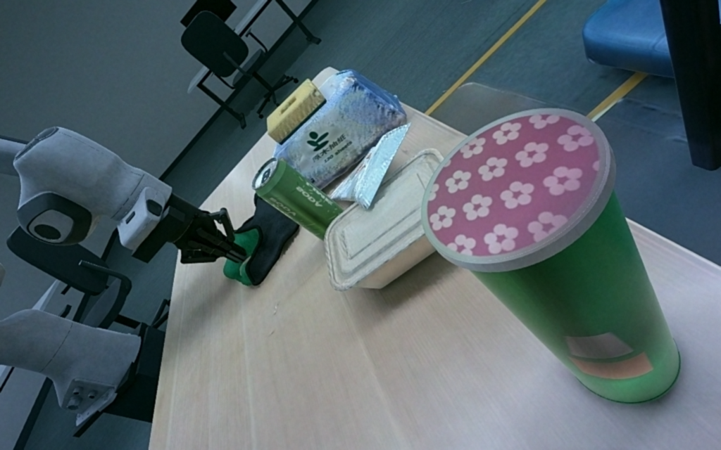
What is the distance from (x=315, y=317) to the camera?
19.33 inches

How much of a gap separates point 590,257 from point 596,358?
88mm

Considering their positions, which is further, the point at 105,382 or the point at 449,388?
the point at 105,382

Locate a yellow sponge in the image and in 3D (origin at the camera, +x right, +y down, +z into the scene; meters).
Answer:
[282, 129], at (-0.127, -0.156, 0.596)

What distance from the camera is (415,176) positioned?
1.338 ft

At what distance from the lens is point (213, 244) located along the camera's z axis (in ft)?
2.161

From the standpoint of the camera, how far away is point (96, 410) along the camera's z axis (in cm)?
79.1

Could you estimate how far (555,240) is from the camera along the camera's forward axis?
111 millimetres

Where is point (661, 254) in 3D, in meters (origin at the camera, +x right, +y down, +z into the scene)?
(0.220, 0.021, 0.267)

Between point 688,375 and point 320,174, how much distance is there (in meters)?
0.519

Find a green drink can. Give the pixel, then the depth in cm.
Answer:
(288, 191), 47.6 cm

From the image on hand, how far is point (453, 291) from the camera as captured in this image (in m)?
0.368

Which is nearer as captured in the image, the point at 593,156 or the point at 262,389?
the point at 593,156

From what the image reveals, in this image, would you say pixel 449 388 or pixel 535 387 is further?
pixel 449 388

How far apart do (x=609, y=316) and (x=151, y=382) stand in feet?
3.056

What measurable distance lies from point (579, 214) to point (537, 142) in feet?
0.124

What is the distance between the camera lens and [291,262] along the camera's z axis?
0.610 m

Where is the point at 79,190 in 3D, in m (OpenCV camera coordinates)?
(-0.389, -0.048, 0.505)

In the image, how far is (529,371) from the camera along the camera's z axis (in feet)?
0.928

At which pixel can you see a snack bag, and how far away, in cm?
(362, 176), 46.9 cm
